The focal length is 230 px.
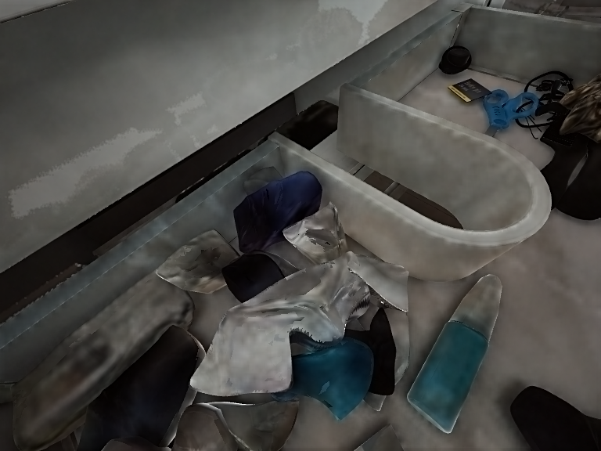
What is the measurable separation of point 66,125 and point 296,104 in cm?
80.1

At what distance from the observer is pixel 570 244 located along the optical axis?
0.21m

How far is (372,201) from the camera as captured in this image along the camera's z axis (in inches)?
6.65

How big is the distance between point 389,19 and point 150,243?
0.949ft

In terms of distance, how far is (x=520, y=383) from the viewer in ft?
0.52

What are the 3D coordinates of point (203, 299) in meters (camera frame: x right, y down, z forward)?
(-0.089, 0.068, 0.210)

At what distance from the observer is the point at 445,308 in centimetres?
18.9

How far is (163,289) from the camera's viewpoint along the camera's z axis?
177 mm

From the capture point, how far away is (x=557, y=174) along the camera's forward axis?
9.63 inches

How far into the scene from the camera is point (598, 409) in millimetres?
149

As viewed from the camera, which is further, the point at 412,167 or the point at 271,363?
the point at 412,167

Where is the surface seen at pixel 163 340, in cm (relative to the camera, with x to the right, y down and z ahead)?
(-10.3, 8.6, 17.1)

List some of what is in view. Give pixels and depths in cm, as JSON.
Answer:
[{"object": "silvery grey packet", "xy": [198, 273], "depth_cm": 17.5}, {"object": "long grey packet", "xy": [145, 309], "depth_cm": 16.8}, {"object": "small teal bottle", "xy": [439, 407], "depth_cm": 13.6}]

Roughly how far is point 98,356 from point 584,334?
0.35m

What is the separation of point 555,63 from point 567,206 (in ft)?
0.80

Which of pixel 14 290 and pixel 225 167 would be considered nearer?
pixel 14 290

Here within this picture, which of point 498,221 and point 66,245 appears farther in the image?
point 66,245

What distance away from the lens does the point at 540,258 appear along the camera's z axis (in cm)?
20.4
